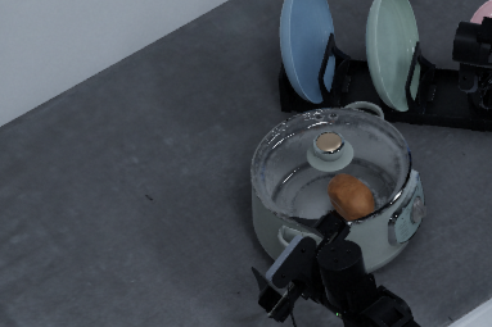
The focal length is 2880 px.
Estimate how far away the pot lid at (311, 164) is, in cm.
429.3
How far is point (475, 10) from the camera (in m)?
4.687
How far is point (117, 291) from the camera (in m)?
4.291
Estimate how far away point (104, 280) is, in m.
4.308
